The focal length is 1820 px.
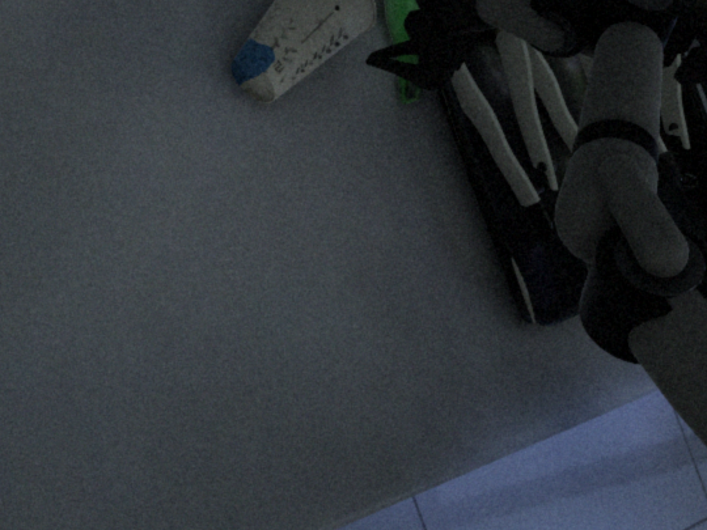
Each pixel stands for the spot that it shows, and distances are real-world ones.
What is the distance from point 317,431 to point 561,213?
13.79 inches

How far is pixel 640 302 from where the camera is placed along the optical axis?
4.001 ft

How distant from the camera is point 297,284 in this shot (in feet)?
5.155

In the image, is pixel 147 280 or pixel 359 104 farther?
pixel 359 104

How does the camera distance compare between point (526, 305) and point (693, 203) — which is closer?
point (526, 305)

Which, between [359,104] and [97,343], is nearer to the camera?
[97,343]

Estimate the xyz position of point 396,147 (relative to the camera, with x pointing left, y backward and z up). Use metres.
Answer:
(-0.040, -1.688, 0.109)

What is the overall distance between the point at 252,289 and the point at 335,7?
0.260 metres

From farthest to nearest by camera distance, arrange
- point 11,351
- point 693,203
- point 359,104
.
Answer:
point 693,203
point 359,104
point 11,351

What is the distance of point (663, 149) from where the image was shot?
74.21 inches

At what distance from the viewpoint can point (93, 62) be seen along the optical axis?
150.7cm

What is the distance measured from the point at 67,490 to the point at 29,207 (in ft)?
0.735

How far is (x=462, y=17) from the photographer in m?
1.485

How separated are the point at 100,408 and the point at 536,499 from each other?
145.8 cm

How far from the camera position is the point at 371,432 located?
157.4 centimetres

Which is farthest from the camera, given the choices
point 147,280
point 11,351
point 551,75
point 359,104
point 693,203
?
point 693,203

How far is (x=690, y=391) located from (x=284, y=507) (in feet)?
1.396

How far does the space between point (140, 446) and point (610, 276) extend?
1.369 ft

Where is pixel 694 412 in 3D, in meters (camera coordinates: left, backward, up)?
(-0.226, -1.198, -0.098)

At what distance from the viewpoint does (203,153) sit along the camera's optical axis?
1549mm

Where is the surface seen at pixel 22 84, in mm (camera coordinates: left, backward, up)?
(264, -1459, 144)

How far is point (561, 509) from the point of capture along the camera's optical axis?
2.799 meters

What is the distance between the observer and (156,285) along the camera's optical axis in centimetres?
148.2
